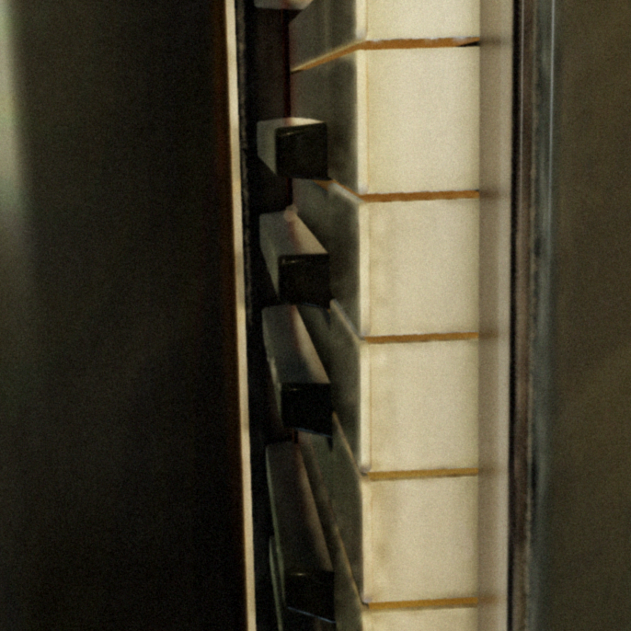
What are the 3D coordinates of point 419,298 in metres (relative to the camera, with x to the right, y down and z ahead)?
(0.017, -0.003, 0.192)

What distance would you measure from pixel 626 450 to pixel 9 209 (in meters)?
0.095

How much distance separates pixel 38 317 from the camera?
15.0 cm

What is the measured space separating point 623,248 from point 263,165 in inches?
6.97

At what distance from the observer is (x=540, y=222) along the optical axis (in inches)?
6.56

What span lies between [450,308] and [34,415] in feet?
0.240

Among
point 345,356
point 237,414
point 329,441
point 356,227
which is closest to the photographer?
point 237,414

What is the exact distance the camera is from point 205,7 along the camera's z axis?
143mm

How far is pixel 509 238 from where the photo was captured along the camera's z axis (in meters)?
0.172

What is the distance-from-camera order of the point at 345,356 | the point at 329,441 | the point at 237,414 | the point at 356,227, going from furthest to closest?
the point at 329,441 > the point at 345,356 > the point at 356,227 > the point at 237,414

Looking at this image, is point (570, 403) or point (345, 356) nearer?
point (570, 403)

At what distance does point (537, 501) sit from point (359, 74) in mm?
71

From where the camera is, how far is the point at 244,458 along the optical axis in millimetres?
159

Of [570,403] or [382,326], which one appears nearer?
[570,403]

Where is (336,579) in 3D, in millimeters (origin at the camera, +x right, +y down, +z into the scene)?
(4, 55, 243)

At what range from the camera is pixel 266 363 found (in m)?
0.342

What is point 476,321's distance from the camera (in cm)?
19.4

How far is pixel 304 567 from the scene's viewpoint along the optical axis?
0.833 ft

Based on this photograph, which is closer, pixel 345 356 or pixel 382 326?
pixel 382 326

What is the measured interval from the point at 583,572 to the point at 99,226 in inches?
3.48

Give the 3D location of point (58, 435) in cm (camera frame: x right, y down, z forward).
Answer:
(-3.4, 1.6, 15.3)

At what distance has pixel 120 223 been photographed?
148mm

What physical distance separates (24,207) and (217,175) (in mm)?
25
